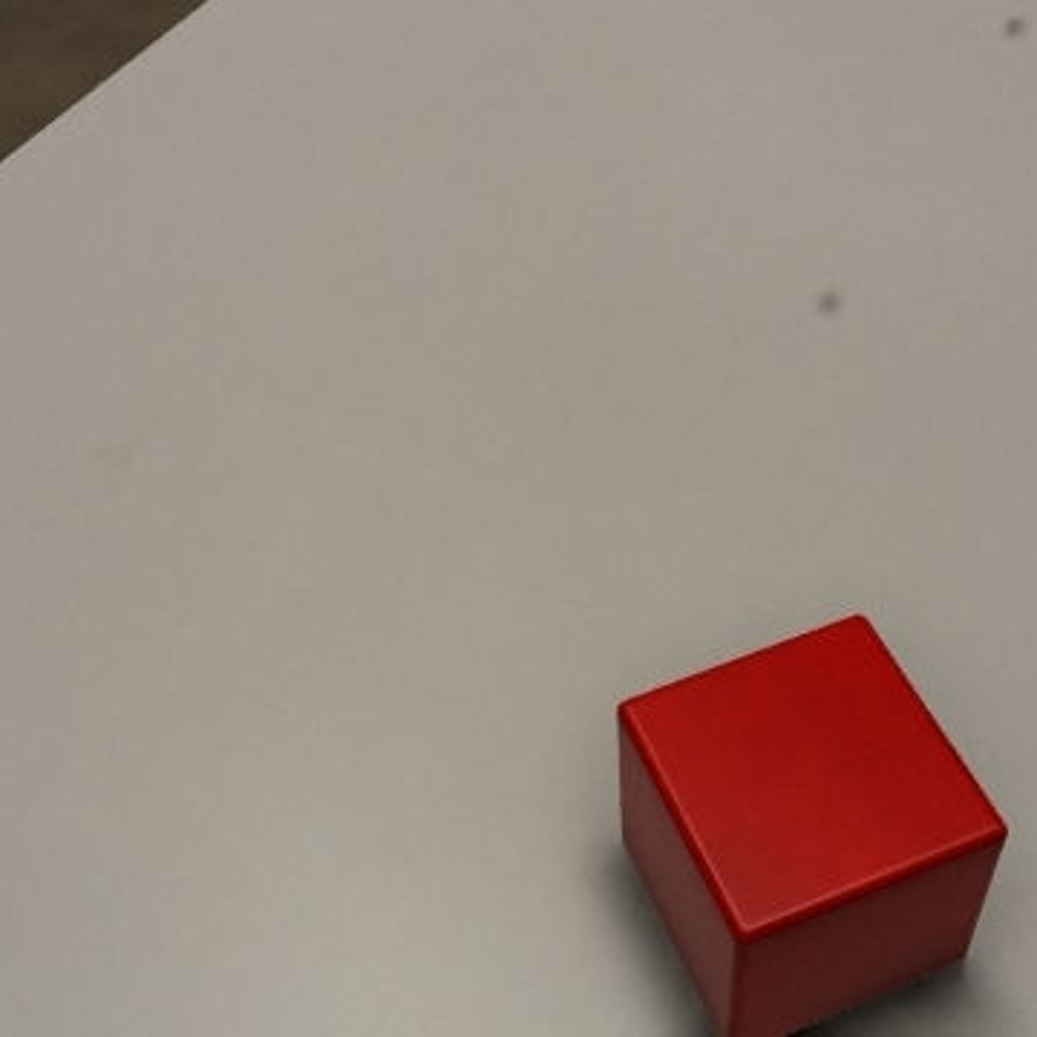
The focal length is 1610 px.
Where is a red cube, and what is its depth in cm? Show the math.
Location: (773, 770)
Edges: (739, 657), (882, 993)
Apparent size = √((882 - 739)² + (993 - 657)²) = 365 px
Actual size ≈ 5.4 cm
Depth = focal length × actual size / apparent size = 1610 × 5.4 / 365 = 23.8 cm
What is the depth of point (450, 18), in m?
0.41
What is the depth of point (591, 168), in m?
0.37
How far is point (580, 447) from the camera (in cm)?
31.5
